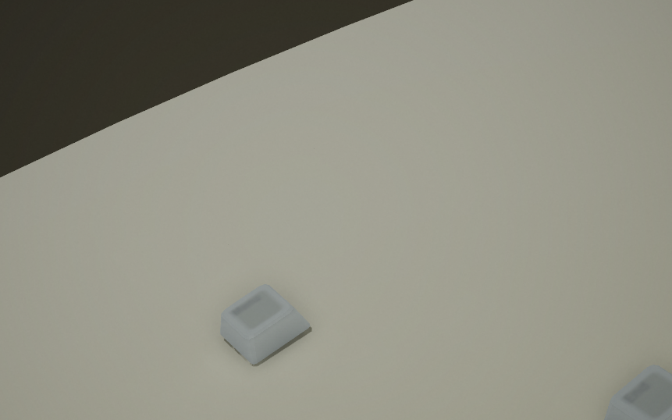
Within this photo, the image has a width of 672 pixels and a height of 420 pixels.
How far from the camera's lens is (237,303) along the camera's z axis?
598 mm

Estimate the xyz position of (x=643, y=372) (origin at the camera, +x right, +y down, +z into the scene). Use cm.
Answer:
(6.2, 3.3, 53.3)

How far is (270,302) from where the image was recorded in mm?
595

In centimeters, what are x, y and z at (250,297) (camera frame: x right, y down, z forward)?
(-1.9, 2.0, 59.8)

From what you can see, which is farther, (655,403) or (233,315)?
(233,315)

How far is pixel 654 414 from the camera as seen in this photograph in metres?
0.525

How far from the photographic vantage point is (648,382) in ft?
1.743

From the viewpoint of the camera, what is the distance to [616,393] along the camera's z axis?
0.531 meters

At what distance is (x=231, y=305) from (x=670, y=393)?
4.55 inches

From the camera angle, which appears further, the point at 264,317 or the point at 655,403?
the point at 264,317

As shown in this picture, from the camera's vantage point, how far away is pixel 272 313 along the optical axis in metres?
0.592

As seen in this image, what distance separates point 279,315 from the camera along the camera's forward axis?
59.1cm

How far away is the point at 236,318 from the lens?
0.595 meters

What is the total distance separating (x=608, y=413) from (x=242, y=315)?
0.100 m

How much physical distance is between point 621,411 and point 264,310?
0.100 meters

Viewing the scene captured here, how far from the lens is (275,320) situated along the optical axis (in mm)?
590

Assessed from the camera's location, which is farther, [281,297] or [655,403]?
[281,297]

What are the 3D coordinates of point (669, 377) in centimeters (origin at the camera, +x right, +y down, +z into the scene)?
(6.7, 3.4, 53.1)
